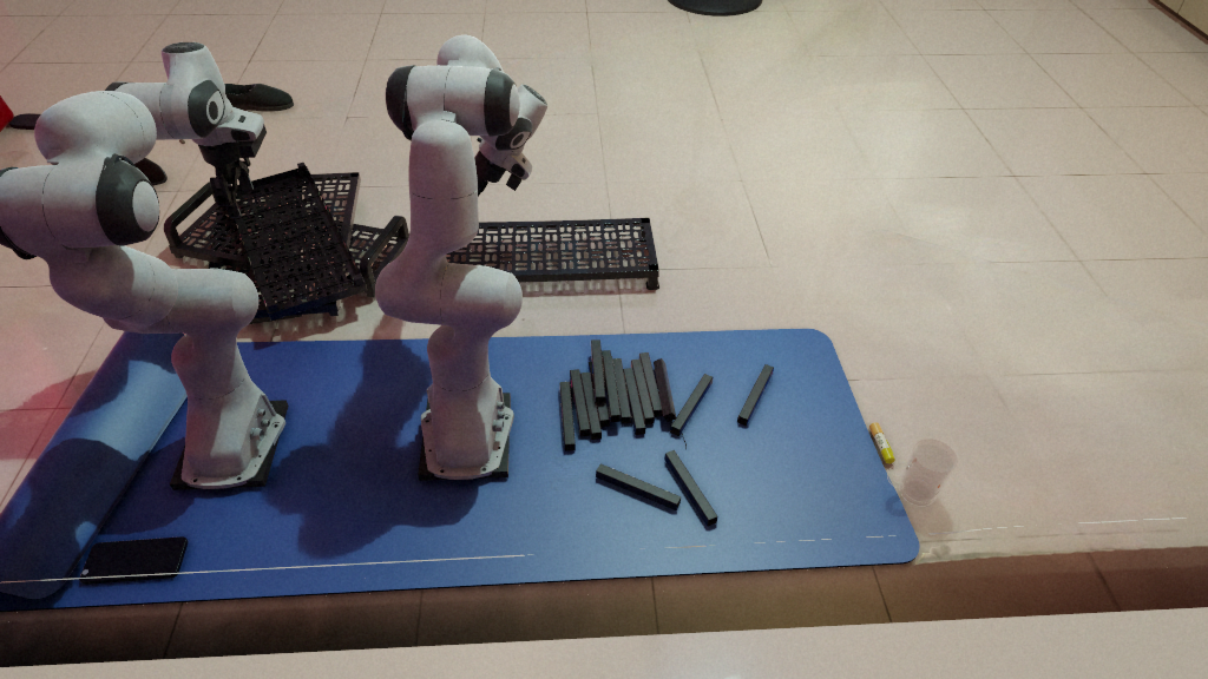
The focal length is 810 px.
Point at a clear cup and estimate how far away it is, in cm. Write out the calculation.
Location: (931, 473)
Endpoints: (901, 494), (950, 448)
Size in pixels = √((950 - 901)² + (494 - 448)²) = 67 px
Actual size ≈ 13.0 cm
Distance from the camera = focal length · actual size / size in pixels = 810 · 13.0 / 67 = 157.2 cm
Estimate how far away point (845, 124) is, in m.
2.573
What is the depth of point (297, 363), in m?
1.766
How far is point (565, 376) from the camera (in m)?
1.753
